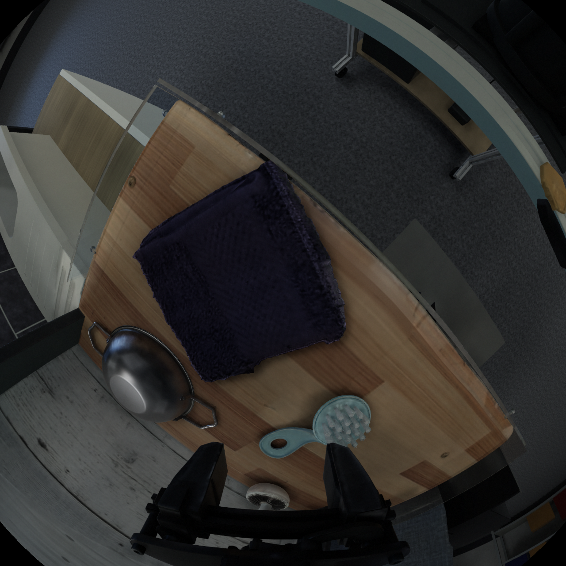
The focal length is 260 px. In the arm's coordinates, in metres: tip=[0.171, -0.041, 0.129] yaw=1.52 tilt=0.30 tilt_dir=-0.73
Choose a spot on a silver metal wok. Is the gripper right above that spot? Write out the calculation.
Silver metal wok: pixel (131, 349)
Where the gripper would land: (291, 394)
Gap right in the picture ~ -0.117 m
Gap up in the picture ~ 0.029 m
Picture right, in the arm's axes = (cos(yaw), sin(yaw)) = (cos(1.52), sin(1.52)) = (0.051, 0.999)
Picture up, in the arm's axes = (-sin(yaw), cos(yaw)) = (-0.999, 0.051)
Move = gap right * picture right + gap up * picture up = -0.117 * (0.051, 0.999) + 0.029 * (-0.999, 0.051) = (-0.035, -0.115) m
Target = tip + move = (0.171, -0.041) + (-0.035, -0.115) = (0.136, -0.156) m
Distance to move = sqrt((-0.035)**2 + (-0.115)**2) = 0.120 m
Lined up (within 0.02 m)? 0.120 >= 0.02, so no
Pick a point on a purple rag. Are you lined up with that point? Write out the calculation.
Purple rag: pixel (278, 288)
Where the gripper would land: (291, 394)
Gap right in the picture ~ -0.006 m
Gap up in the picture ~ 0.081 m
Picture right, in the arm's axes = (cos(yaw), sin(yaw)) = (cos(1.52), sin(1.52)) = (0.051, 0.999)
Picture up, in the arm's axes = (-sin(yaw), cos(yaw)) = (-0.999, 0.051)
Move = gap right * picture right + gap up * picture up = -0.006 * (0.051, 0.999) + 0.081 * (-0.999, 0.051) = (-0.081, -0.002) m
Target = tip + move = (0.171, -0.041) + (-0.081, -0.002) = (0.090, -0.043) m
Distance to move = sqrt((-0.081)**2 + (-0.002)**2) = 0.081 m
Lined up (within 0.02 m)? 0.081 >= 0.02, so no
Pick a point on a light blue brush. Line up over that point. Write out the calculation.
Light blue brush: pixel (346, 428)
Where the gripper would land: (291, 394)
Gap right in the picture ~ 0.039 m
Gap up in the picture ~ -0.007 m
Picture right, in the arm's axes = (cos(yaw), sin(yaw)) = (cos(1.52), sin(1.52)) = (0.051, 0.999)
Picture up, in the arm's axes = (-sin(yaw), cos(yaw)) = (-0.999, 0.051)
Move = gap right * picture right + gap up * picture up = 0.039 * (0.051, 0.999) + (-0.007) * (-0.999, 0.051) = (0.009, 0.039) m
Target = tip + move = (0.171, -0.041) + (0.009, 0.039) = (0.180, -0.002) m
Distance to move = sqrt(0.009**2 + 0.039**2) = 0.040 m
Already lined up (within 0.02 m)? 0.040 >= 0.02, so no
